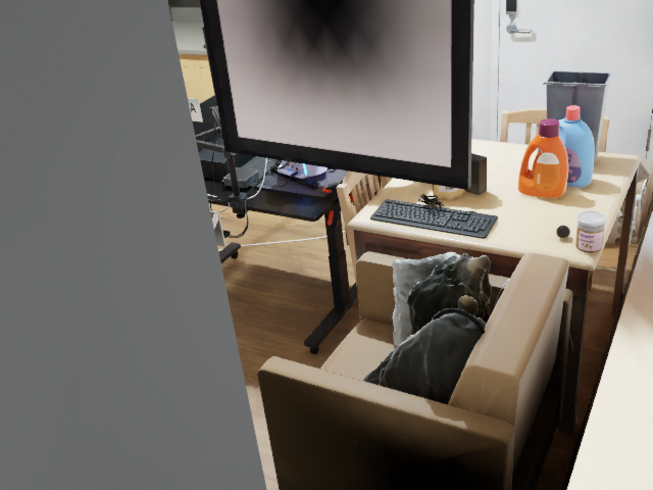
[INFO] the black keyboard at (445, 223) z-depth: 261 centimeters
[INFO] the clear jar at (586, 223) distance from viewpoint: 232 centimeters
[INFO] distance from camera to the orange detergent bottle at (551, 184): 268 centimeters
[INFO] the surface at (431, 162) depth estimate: 154 centimeters
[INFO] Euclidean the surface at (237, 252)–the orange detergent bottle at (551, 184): 197 centimeters
